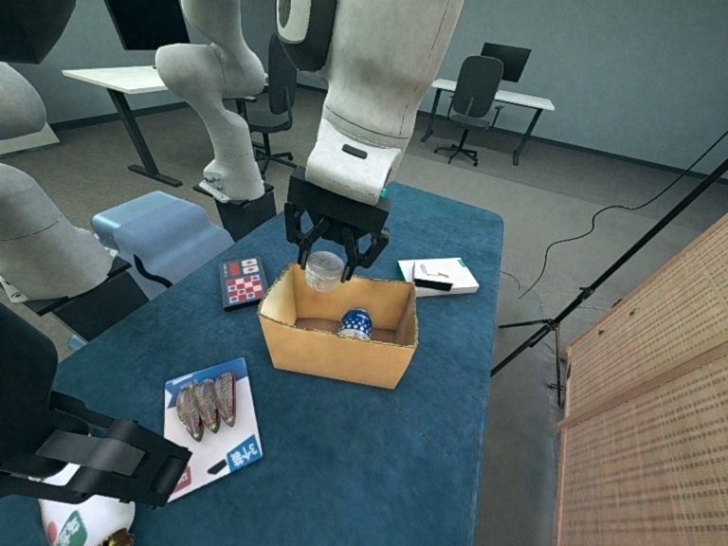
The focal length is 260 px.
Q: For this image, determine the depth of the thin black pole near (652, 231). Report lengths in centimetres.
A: 73.6 centimeters
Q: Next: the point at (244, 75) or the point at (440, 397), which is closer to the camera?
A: The point at (440, 397)
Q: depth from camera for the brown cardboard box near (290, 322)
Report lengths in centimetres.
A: 51.8 centimeters
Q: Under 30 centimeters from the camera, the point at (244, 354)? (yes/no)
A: No
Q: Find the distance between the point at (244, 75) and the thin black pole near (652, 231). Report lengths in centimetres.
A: 120.8 centimeters
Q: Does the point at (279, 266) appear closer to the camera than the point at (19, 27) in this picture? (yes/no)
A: No
